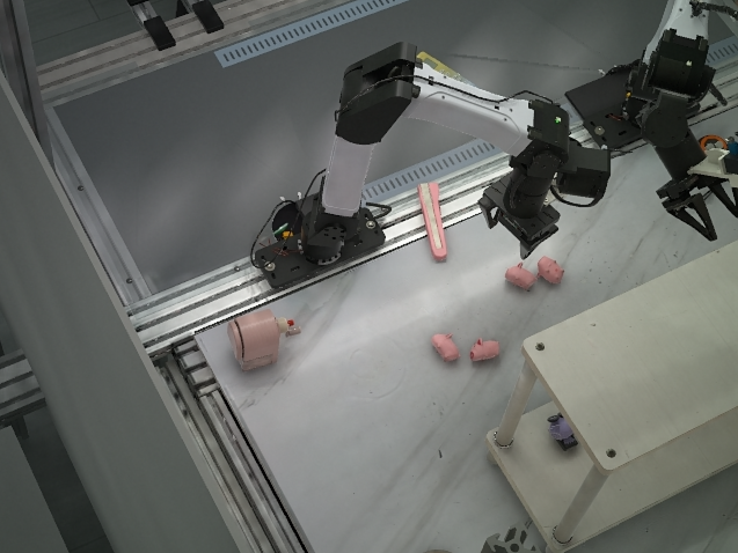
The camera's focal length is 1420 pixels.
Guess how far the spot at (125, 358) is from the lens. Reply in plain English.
I'd say 1.13 m.

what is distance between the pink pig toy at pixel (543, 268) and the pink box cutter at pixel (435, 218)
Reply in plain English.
They're about 0.19 m apart.

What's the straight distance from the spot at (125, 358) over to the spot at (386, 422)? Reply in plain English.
approx 0.98 m

